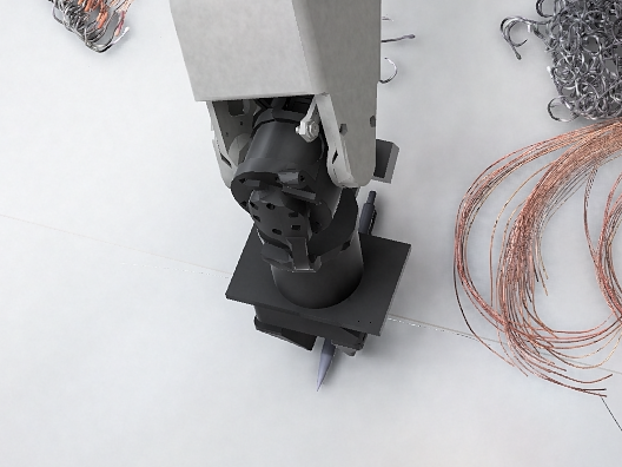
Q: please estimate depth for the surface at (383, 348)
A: 1.32 m
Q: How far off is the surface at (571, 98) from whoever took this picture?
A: 1.33 m
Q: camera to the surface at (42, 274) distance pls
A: 1.38 m
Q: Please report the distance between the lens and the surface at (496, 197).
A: 1.33 m
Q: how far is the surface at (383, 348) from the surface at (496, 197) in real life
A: 0.13 m
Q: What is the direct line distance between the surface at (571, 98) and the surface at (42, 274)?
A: 0.39 m
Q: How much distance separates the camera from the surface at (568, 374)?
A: 1.29 m
